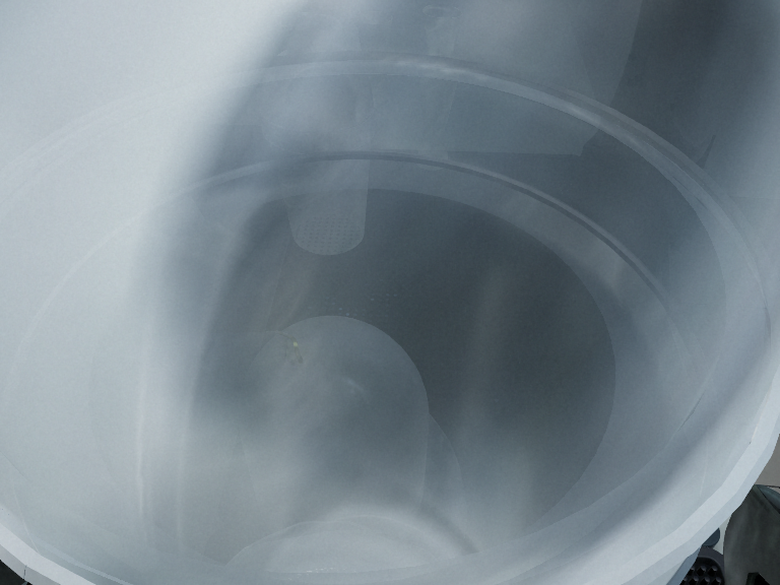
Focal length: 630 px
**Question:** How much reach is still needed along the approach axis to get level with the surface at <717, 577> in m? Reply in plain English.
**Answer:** Something like 0.176 m.

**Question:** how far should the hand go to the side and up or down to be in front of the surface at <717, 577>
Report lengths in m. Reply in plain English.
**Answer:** Shift it 0.170 m right and 0.232 m down.

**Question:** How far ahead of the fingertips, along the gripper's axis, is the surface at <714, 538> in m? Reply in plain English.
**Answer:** It's 0.197 m.

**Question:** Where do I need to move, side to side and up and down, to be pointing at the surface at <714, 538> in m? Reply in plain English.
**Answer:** 0.176 m right and 0.226 m down.

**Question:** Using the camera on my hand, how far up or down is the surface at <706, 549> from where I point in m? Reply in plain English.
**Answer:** That's 0.228 m down, gripper frame.

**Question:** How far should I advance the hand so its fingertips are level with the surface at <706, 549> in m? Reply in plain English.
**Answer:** 0.191 m more.

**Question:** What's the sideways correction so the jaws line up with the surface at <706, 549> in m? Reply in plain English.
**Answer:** Looks like 0.169 m right.

